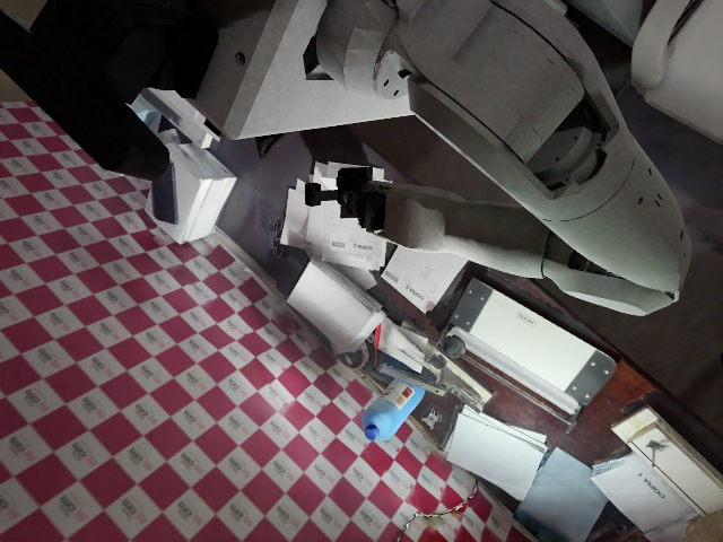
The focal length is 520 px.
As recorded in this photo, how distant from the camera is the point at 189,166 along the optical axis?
1.256m

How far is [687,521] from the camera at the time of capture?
977 mm

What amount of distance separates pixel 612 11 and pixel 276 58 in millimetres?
1093

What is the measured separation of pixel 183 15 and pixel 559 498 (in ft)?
3.968

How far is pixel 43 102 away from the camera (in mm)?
359

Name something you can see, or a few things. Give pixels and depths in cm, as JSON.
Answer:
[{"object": "white sheet", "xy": [359, 274], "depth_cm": 124.9}, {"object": "black smartphone", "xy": [170, 213], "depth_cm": 131.9}]

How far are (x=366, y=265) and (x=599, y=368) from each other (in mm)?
542

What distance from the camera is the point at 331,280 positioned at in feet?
4.086

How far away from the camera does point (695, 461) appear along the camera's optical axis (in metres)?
0.939

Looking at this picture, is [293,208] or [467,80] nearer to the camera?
[467,80]

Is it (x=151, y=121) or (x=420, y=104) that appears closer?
(x=420, y=104)

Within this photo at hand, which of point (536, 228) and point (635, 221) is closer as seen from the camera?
point (635, 221)

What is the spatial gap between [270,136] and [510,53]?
739 millimetres

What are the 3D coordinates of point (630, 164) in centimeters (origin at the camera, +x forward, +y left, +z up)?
(45.7, -23.9, 9.5)

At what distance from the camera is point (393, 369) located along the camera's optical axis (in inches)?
43.38

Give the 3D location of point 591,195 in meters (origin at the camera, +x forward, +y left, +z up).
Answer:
(0.450, -0.201, 0.066)

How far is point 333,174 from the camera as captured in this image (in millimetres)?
1191

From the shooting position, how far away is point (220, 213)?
1410 mm
